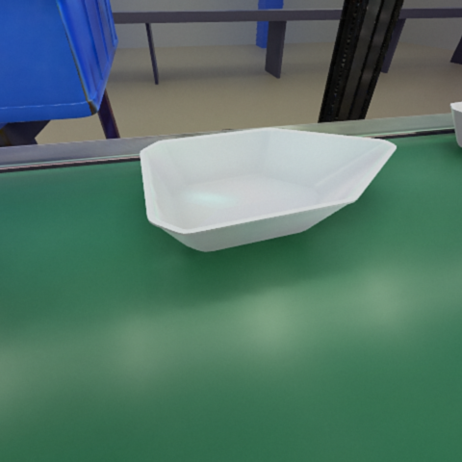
Looking at the picture, what's the actual width of the white tray at 220,195 (m)? Tell me briefly.
Answer: Roughly 0.103 metres.
Give me the depth of the white tray at 220,195. Answer in m. Tell me briefly.
Answer: It's about 0.149 metres away.
